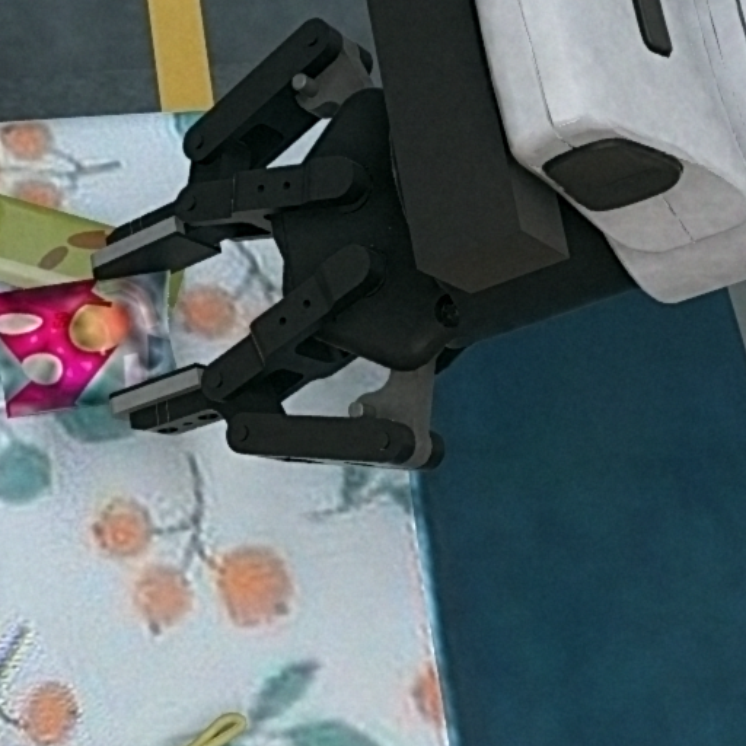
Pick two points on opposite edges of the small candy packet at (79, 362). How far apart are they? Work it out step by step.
Physical size ≈ 4.2 cm
Opposite edges: (68, 282), (86, 407)
Size in pixels = √((86 - 68)² + (407 - 282)²) = 126 px
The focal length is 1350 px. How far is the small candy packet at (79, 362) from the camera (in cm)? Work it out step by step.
Distance = focal length · physical size / size in pixels = 1350 · 4.2 / 126 = 45.0 cm
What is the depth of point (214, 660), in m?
0.48
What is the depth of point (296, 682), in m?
0.49
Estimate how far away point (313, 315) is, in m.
0.38
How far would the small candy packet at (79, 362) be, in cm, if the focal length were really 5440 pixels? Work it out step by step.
Distance = focal length · physical size / size in pixels = 5440 · 4.2 / 126 = 181.3 cm
